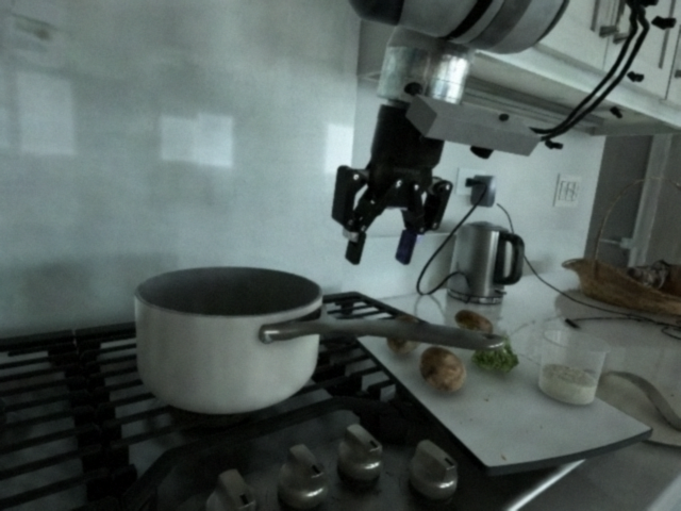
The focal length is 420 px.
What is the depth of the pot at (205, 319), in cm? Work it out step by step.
Actual size ≈ 31.5 cm
Edge pixels: (136, 343), (480, 331)
Apparent size = √((480 − 136)² + (343 − 331)²) = 344 px
Depth = focal length × actual size / apparent size = 420 × 31.5 / 344 = 38.5 cm
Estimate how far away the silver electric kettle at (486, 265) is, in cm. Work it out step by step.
Actual size ≈ 19.9 cm
Edge pixels: (480, 304), (494, 223)
Apparent size = √((494 − 480)² + (304 − 223)²) = 82 px
Depth = focal length × actual size / apparent size = 420 × 19.9 / 82 = 101.9 cm
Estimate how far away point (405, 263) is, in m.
0.503
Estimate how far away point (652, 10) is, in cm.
92.9
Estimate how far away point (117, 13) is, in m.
0.599
